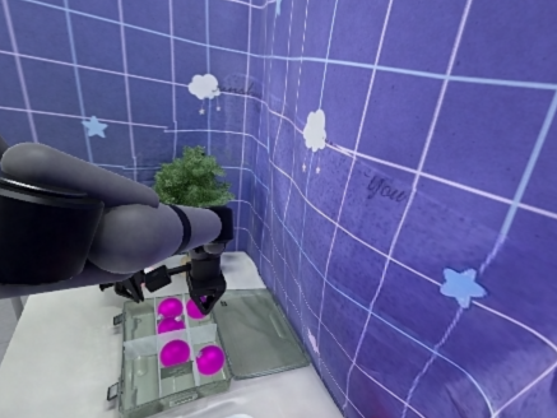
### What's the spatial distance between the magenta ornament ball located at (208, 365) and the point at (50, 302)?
~473 millimetres

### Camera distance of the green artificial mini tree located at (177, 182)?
Maybe 798 millimetres.

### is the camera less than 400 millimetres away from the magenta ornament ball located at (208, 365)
nope

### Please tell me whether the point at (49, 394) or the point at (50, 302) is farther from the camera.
Farther: the point at (50, 302)

